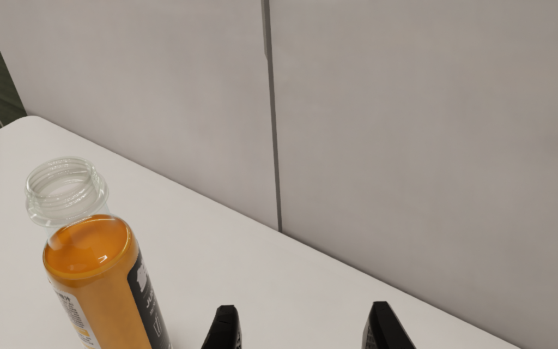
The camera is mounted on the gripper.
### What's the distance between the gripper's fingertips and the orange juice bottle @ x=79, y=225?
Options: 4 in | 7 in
7 in

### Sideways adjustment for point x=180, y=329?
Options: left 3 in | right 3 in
left 3 in

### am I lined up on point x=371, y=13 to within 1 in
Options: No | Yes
No

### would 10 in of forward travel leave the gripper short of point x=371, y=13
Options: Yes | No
No

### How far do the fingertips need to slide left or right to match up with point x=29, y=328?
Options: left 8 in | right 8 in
left 8 in

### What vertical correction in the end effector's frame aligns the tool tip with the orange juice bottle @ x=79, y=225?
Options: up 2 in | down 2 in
down 2 in

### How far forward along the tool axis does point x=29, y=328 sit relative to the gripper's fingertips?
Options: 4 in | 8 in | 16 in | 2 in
8 in

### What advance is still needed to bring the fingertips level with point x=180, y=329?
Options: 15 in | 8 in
8 in

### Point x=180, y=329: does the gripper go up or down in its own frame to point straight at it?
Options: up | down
down

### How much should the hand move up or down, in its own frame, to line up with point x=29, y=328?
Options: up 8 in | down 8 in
down 8 in

